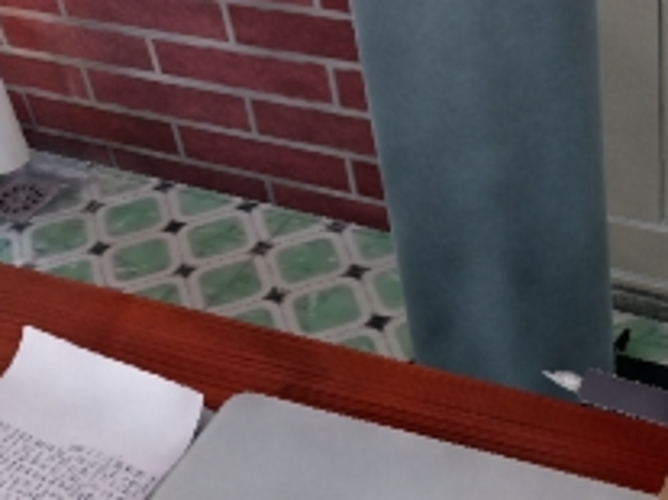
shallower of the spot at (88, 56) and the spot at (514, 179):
the spot at (514, 179)
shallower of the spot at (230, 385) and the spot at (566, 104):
the spot at (230, 385)
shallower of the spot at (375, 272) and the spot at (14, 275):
the spot at (14, 275)
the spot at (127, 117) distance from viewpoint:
73.1 inches
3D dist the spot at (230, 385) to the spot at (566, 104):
12.6 inches
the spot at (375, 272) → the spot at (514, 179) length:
28.8 inches
